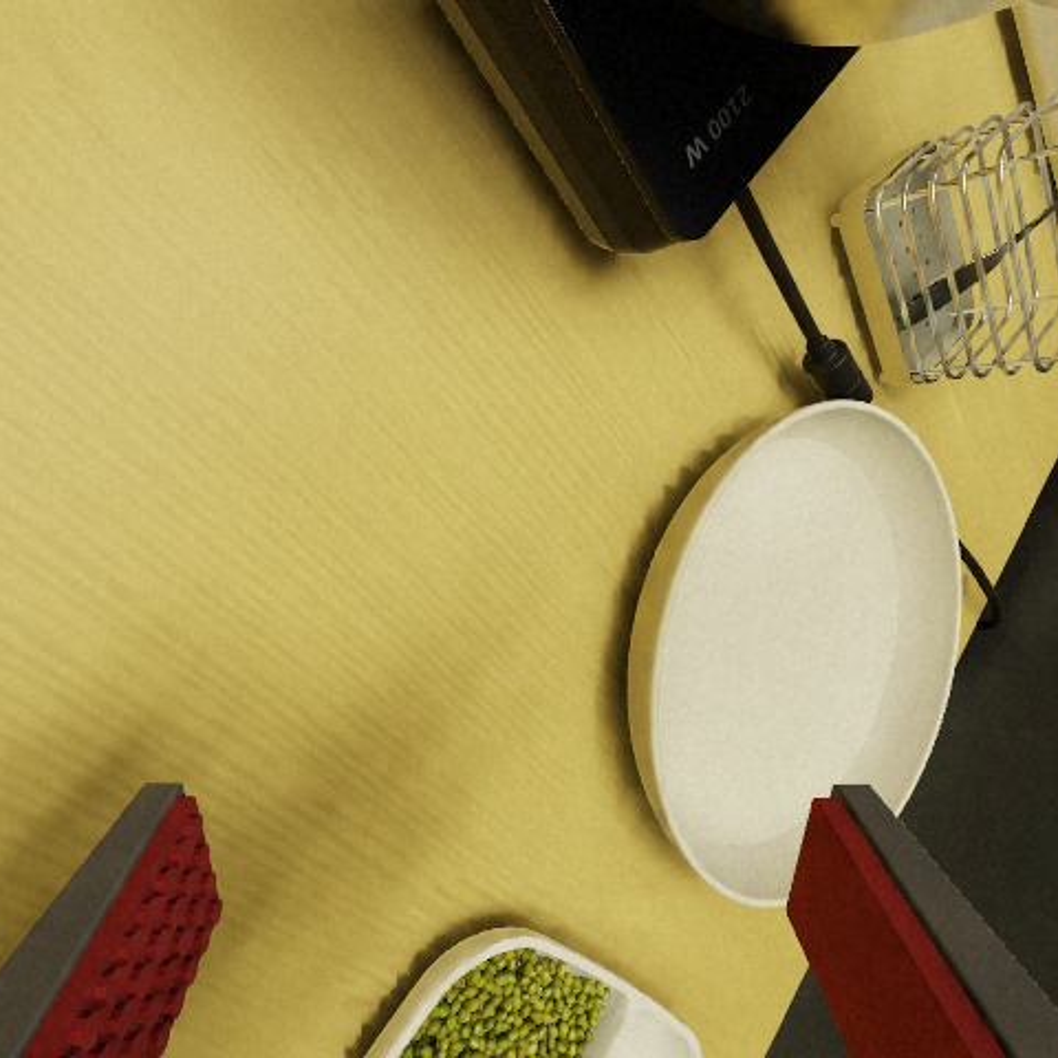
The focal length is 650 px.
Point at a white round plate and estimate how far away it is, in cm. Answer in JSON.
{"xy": [805, 534], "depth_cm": 29.8}
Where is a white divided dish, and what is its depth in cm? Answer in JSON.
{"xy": [644, 1028], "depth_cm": 27.0}
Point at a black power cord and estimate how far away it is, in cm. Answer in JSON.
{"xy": [832, 378], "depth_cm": 26.2}
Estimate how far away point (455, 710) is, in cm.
21.5
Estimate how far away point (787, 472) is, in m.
0.287
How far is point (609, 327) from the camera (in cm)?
23.3
